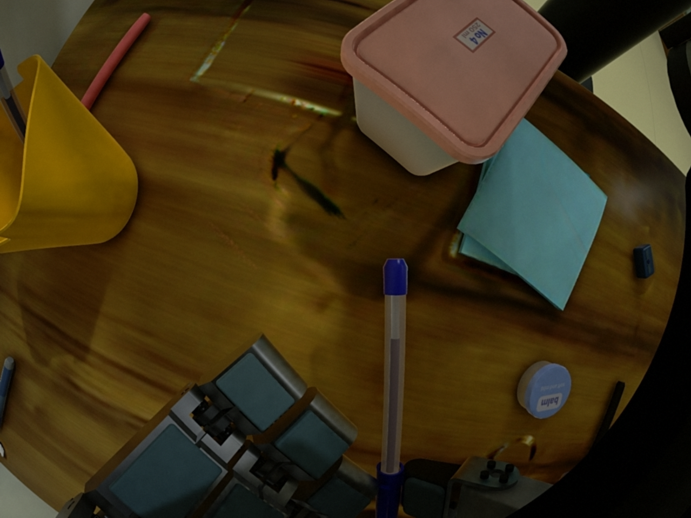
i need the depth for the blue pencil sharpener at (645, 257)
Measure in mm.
180 mm
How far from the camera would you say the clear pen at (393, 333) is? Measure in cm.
11.3 cm
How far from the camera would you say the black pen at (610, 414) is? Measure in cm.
18.0 cm
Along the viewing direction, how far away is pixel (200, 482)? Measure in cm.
7.1 cm
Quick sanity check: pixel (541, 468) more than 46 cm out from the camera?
Nope
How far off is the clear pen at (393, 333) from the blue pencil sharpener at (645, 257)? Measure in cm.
24.2 cm
